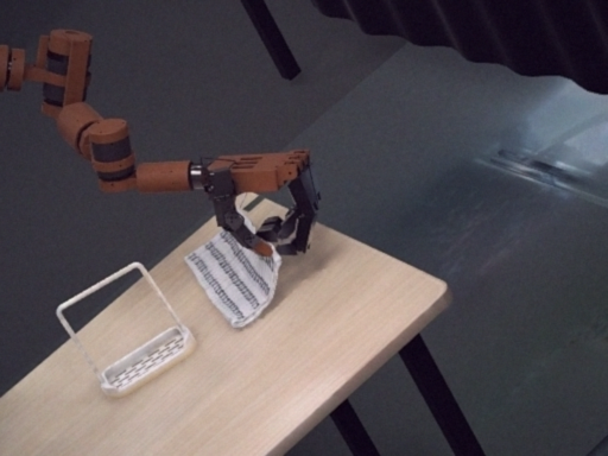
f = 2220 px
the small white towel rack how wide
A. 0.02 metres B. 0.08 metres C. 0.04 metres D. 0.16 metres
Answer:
D.
